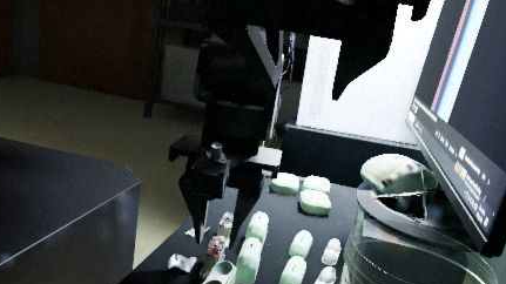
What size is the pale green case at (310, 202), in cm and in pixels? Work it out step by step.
Real span ≈ 4.2 cm
Endpoints: (300, 202), (329, 202)
Span in pixels = 329 - 300 = 29 px
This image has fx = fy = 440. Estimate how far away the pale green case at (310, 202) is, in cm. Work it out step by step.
Distance = focal length * real span / span in pixels = 440 * 4.2 / 29 = 63.7 cm
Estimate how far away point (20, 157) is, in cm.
75.5
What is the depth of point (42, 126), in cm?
181.8
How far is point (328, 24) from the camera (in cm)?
18.0
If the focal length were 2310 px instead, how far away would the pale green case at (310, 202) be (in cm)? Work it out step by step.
Distance = focal length * real span / span in pixels = 2310 * 4.2 / 29 = 334.6 cm
